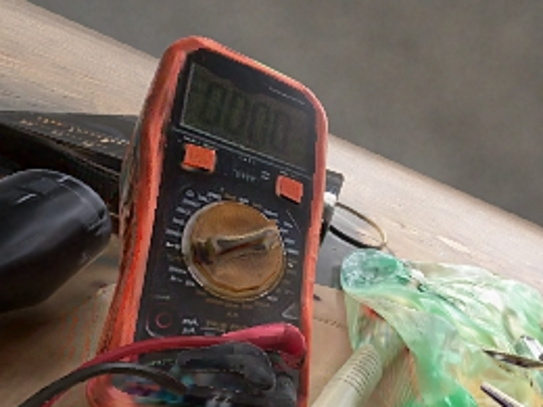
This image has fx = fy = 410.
[request] Say which is nearer to the lens: the spot at pixel (456, 355) or the spot at pixel (203, 259).
[reply] The spot at pixel (203, 259)
[request] Between the spot at pixel (324, 122) and the spot at pixel (241, 203), what's closest to the camera?
[reply] The spot at pixel (241, 203)
[request] What's nearer the camera in this picture, the spot at pixel (257, 180) or the spot at pixel (260, 278)?
[reply] The spot at pixel (260, 278)
